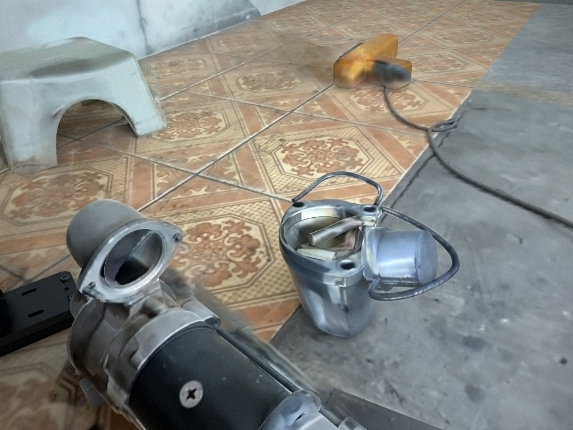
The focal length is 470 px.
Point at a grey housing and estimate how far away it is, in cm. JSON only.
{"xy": [336, 289], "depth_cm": 41.7}
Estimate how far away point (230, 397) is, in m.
0.31
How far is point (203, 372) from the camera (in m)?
0.32
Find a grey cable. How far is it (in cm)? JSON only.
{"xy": [440, 124], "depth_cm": 88.7}
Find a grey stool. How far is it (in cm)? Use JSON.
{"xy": [71, 67], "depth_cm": 80.2}
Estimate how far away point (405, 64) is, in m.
1.05
